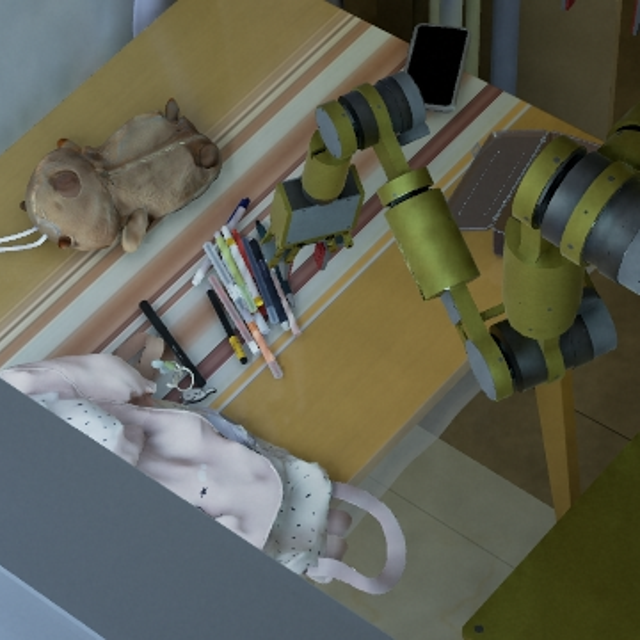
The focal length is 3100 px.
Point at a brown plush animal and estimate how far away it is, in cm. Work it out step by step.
Position in the image: (153, 178)
Endpoints: (48, 153), (130, 252)
Span in the image = sqrt((130 - 48)**2 + (252 - 153)**2) = 129 px
Actual span ~ 16.0 cm
Depth = focal length * actual span / span in the image = 3100 * 16.0 / 129 = 384.5 cm
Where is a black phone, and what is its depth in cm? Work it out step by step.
Position in the image: (441, 48)
Endpoints: (406, 60), (462, 72)
Span in the image = sqrt((462 - 406)**2 + (72 - 60)**2) = 57 px
Actual span ~ 7.4 cm
Depth = focal length * actual span / span in the image = 3100 * 7.4 / 57 = 402.5 cm
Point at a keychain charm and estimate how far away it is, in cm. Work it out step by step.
Position in the image: (196, 397)
Endpoints: (153, 361), (204, 399)
Span in the image = sqrt((204 - 153)**2 + (399 - 361)**2) = 64 px
Actual span ~ 7.7 cm
Depth = focal length * actual span / span in the image = 3100 * 7.7 / 64 = 373.0 cm
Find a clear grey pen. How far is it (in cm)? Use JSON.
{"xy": [224, 278], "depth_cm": 371.0}
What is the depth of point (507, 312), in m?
3.18
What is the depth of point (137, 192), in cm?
377.2
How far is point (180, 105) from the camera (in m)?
3.94
